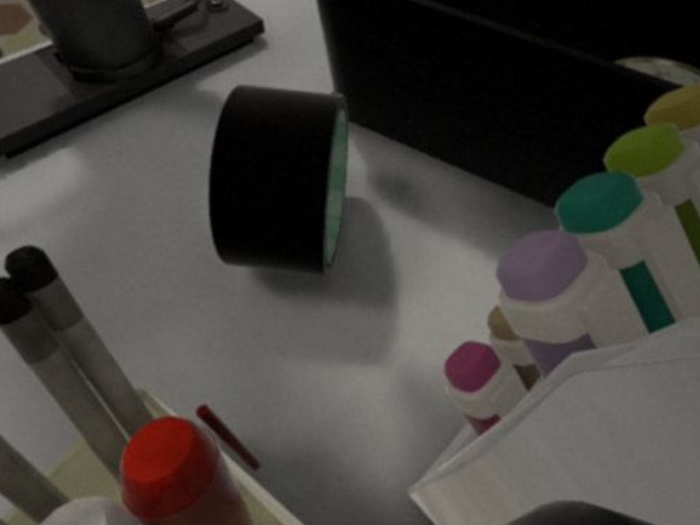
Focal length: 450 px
which nearer the spot at pixel 90,3 vs the black capped pen seen at 15,306:
the black capped pen seen at 15,306
3D dist the black tape roll seen at 256,136 to the red marker seen at 172,501:
13.6 cm
depth offset the black tape roll seen at 256,136 relative to the spot at pixel 79,427:
5.6 cm
